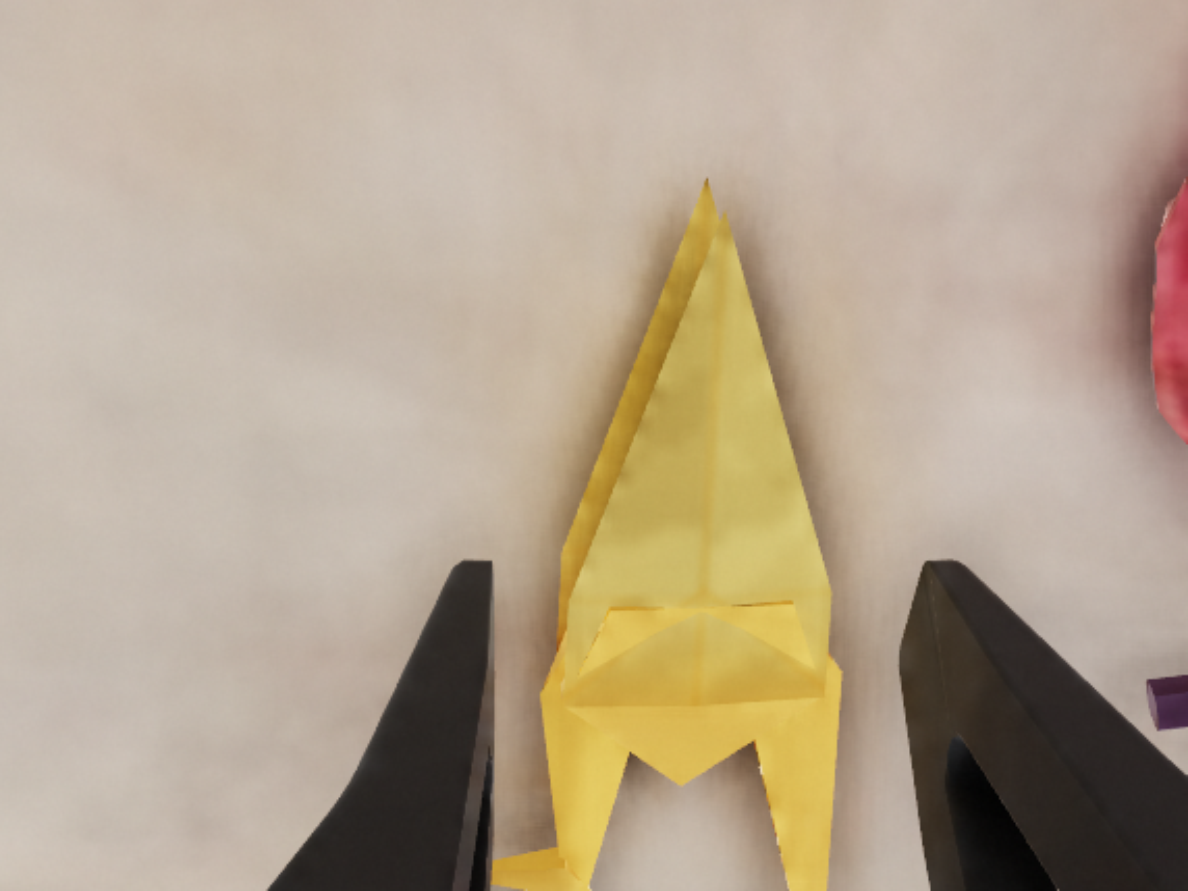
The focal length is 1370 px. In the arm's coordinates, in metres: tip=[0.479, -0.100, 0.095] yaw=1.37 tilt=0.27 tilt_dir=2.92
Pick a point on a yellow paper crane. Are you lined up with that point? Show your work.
Yellow paper crane: pixel (688, 457)
Where the gripper would land: (690, 554)
Error right in the image ≈ -0.001 m
Error up in the image ≈ 0.010 m
Image right, in the arm's axes = (cos(yaw), sin(yaw)) = (cos(1.37), sin(1.37)) = (0.199, 0.980)
Image up, in the arm's axes = (-sin(yaw), cos(yaw)) = (-0.980, 0.199)
Move = error right × image right + error up × image up = -0.001 × (0.199, 0.980) + 0.010 × (-0.980, 0.199) = (-0.010, 0.001) m
Target = tip + move = (0.479, -0.100) + (-0.010, 0.001) = (0.469, -0.099) m
Distance to move = √((-0.010)² + 0.001²) = 0.010 m
Lined up (within 0.02 m)? 0.010 < 0.02, so yes
